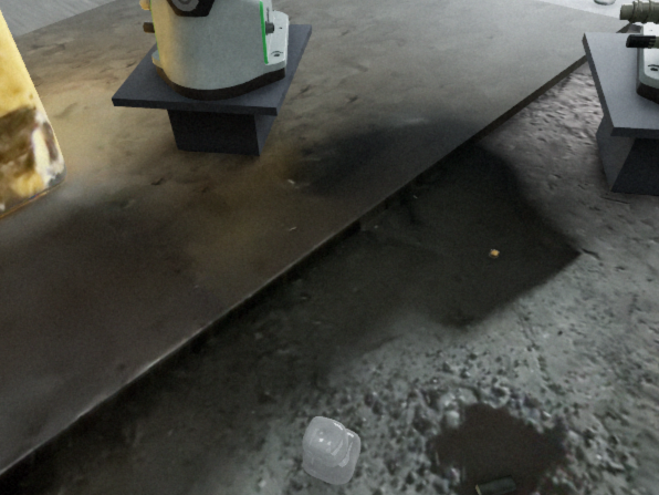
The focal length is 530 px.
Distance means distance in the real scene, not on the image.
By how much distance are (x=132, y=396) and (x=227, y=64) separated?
0.408 m

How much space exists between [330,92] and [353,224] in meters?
0.330

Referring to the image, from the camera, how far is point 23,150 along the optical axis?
27.05 inches

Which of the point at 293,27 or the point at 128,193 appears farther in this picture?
the point at 293,27

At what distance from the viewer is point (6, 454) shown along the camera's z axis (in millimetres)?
469

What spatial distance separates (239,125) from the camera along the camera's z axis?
2.489ft

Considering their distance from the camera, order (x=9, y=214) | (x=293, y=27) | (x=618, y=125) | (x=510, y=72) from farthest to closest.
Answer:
(x=510, y=72), (x=293, y=27), (x=9, y=214), (x=618, y=125)

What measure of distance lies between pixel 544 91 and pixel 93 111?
76.5cm

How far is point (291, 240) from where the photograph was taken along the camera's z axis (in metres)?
0.665

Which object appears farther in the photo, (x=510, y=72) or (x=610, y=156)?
(x=510, y=72)

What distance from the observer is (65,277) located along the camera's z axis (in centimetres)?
63.1

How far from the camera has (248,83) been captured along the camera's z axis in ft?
2.255

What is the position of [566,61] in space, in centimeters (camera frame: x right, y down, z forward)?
(39.7, -31.3, 95.6)

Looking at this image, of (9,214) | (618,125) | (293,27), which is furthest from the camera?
(293,27)

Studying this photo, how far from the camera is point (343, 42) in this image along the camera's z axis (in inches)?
41.48

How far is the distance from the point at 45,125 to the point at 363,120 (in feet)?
1.515

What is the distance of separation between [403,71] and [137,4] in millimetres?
706

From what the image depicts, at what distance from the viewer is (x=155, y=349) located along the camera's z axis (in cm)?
55.1

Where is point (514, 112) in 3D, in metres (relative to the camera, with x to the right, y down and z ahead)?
(0.288, -0.211, 0.878)

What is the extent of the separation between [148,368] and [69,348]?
99mm

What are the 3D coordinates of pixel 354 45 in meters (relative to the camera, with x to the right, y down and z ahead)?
(0.043, -0.382, 1.041)

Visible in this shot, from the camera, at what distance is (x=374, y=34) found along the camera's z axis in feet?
3.512
